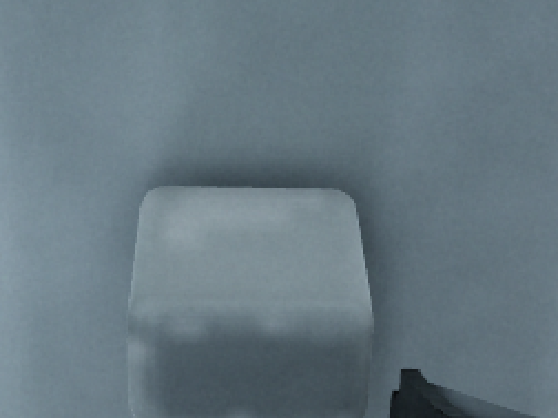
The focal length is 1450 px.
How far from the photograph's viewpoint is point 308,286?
0.205 meters

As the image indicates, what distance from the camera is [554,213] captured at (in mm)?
240

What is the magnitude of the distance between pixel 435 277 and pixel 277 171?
0.109ft

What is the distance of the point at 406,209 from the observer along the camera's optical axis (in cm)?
23.9

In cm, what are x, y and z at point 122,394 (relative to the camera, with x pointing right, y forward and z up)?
(-2.8, 25.4, -3.3)

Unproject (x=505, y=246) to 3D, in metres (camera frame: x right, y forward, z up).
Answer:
(0.037, 0.243, -0.006)

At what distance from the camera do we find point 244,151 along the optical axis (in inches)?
9.19

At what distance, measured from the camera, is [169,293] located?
20.2 centimetres

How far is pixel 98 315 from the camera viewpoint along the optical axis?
0.247 m

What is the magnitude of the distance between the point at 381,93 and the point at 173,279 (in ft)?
0.158

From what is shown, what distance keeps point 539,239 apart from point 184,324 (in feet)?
0.232

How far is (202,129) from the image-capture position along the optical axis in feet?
0.759

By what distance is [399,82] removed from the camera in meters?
0.229

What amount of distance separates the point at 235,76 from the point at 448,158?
37 mm
